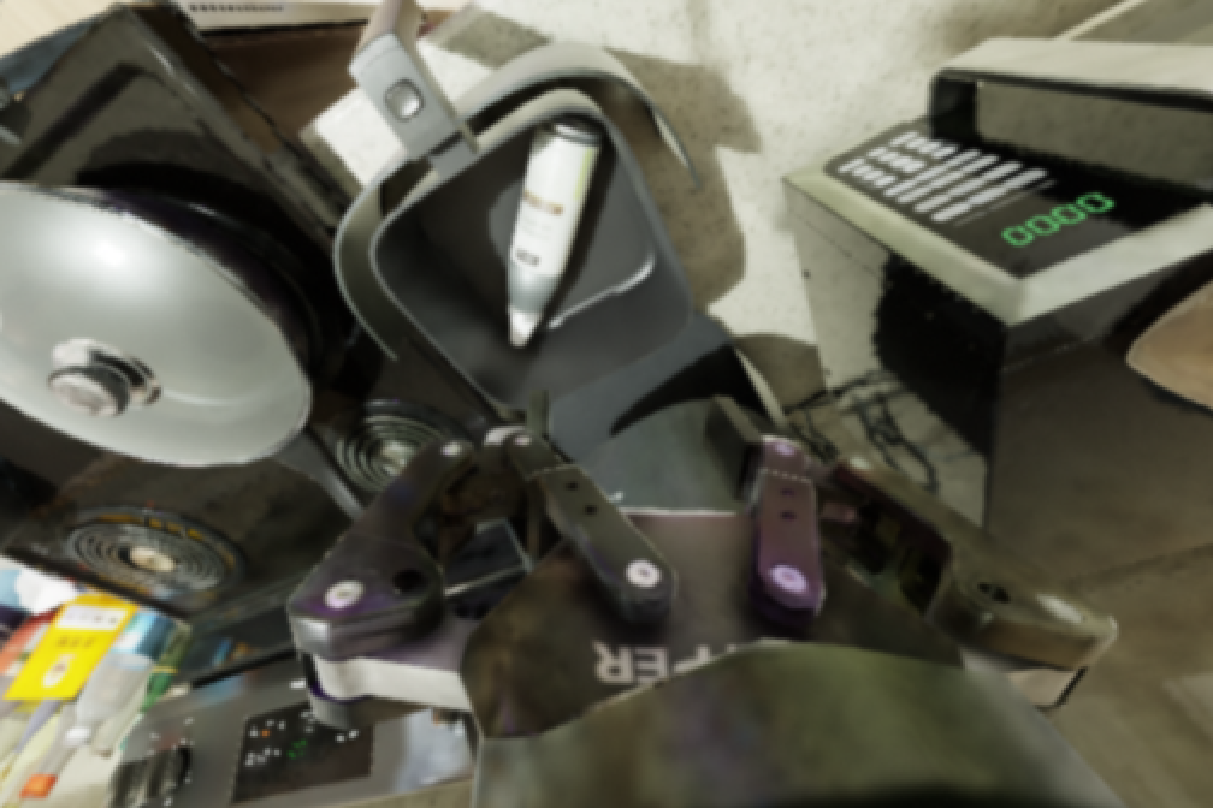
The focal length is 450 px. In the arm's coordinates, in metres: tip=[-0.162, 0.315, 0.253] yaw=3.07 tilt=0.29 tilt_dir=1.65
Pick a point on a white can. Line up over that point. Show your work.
White can: at (576, 147)
Going straight down, the gripper lands at: (580, 198)
Offset right in the picture ≈ -0.007 m
Offset up in the picture ≈ 0.039 m
Picture right, in the arm's axes = (cos(yaw), sin(yaw)) = (cos(3.07), sin(3.07)) = (-0.997, 0.072)
Picture up, in the arm's axes = (-sin(yaw), cos(yaw)) = (-0.072, -0.997)
Move = offset right × picture right + offset up × picture up = -0.007 × (-0.997, 0.072) + 0.039 × (-0.072, -0.997) = (0.004, -0.039) m
Target = tip + move = (-0.162, 0.315) + (0.004, -0.039) = (-0.158, 0.276) m
Distance to move = √(0.004² + (-0.039)²) = 0.039 m
Lined up before moving (within 0.02 m)? 0.039 ≥ 0.02, so no
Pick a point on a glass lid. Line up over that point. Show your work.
Glass lid: at (99, 294)
Going straight down, the gripper lands at: (580, 198)
Offset right in the picture ≈ -0.333 m
Offset up in the picture ≈ -0.049 m
Picture right, in the arm's axes = (cos(yaw), sin(yaw)) = (cos(3.07), sin(3.07)) = (-0.997, 0.072)
Picture up, in the arm's axes = (-sin(yaw), cos(yaw)) = (-0.072, -0.997)
Move = offset right × picture right + offset up × picture up = -0.333 × (-0.997, 0.072) + (-0.049) × (-0.072, -0.997) = (0.336, 0.025) m
Target = tip + move = (-0.162, 0.315) + (0.336, 0.025) = (0.174, 0.340) m
Distance to move = √(0.336² + 0.025²) = 0.337 m
Lined up before moving (within 0.02 m)? 0.337 ≥ 0.02, so no
